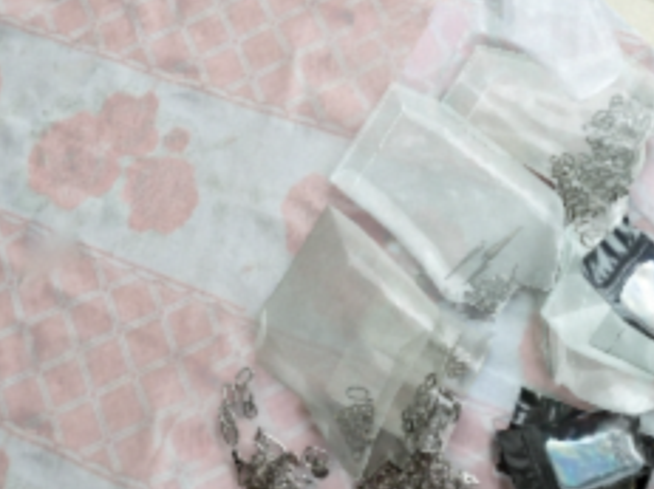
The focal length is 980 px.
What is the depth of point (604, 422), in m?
0.66
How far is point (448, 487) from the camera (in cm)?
66.4
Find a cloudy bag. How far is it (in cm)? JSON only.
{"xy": [567, 360], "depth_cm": 67.8}
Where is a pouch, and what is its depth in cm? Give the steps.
Pixel: (553, 479)
Edge pixels: (509, 471), (645, 445)
Apparent size = sqrt((645 - 509)^2 + (471 - 445)^2) = 138 px
True size ≈ 9.0 cm
Depth = focal length * true size / apparent size = 980 * 9.0 / 138 = 63.9 cm
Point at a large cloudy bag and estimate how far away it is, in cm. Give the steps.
Pixel: (338, 354)
Edge pixels: (271, 296), (403, 381)
Apparent size = sqrt((403 - 271)^2 + (381 - 296)^2) = 157 px
True size ≈ 11.5 cm
Depth = focal length * true size / apparent size = 980 * 11.5 / 157 = 71.8 cm
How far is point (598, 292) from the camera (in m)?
0.68
